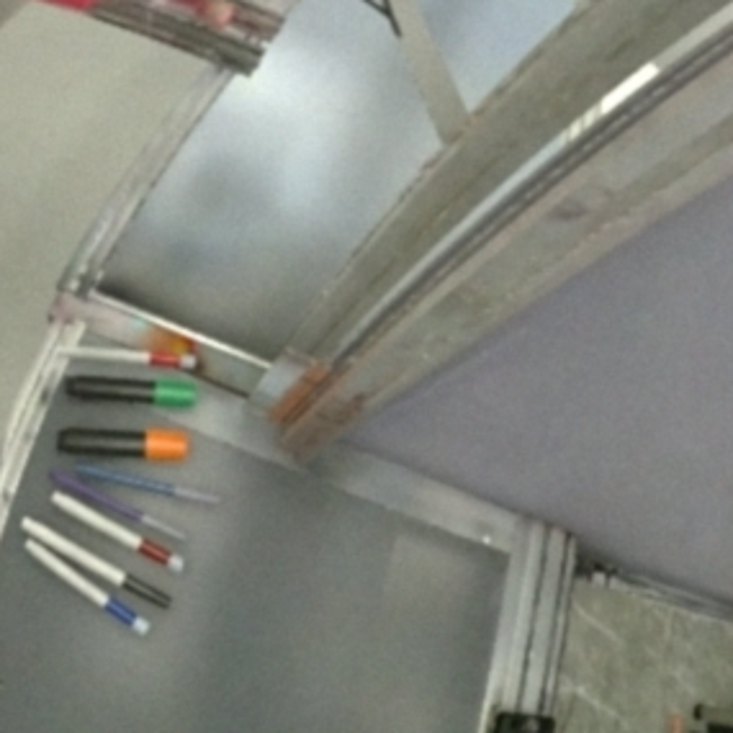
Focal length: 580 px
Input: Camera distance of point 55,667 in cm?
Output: about 34.9 centimetres
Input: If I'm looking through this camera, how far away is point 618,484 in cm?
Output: about 43.5 centimetres
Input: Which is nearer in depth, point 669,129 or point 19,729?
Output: point 669,129
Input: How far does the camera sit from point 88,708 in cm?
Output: about 34.6 centimetres
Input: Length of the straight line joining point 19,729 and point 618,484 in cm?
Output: about 51.6 centimetres
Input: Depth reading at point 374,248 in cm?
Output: about 33.8 centimetres
